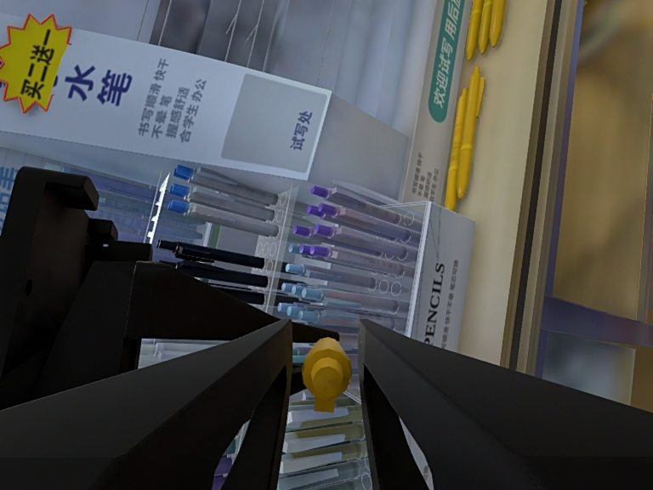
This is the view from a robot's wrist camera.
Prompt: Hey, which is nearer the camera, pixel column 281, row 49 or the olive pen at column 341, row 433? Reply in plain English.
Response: Between the olive pen at column 341, row 433 and pixel column 281, row 49, the nearer to the camera turns out to be the olive pen at column 341, row 433.

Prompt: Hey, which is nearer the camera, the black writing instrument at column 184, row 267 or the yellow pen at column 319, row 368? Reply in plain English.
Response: Between the yellow pen at column 319, row 368 and the black writing instrument at column 184, row 267, the nearer to the camera turns out to be the yellow pen.

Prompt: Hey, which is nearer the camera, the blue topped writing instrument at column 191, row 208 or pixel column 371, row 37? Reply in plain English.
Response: Between pixel column 371, row 37 and the blue topped writing instrument at column 191, row 208, the nearer to the camera turns out to be the blue topped writing instrument at column 191, row 208.

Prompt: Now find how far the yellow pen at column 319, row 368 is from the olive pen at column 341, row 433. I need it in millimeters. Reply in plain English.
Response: The distance of the olive pen at column 341, row 433 from the yellow pen at column 319, row 368 is about 239 mm.

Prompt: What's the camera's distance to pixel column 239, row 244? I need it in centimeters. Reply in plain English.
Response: Looking through the camera, pixel column 239, row 244 is about 32.9 cm away.

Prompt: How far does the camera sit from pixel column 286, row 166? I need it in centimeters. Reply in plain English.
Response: Pixel column 286, row 166 sits 26.5 cm from the camera.

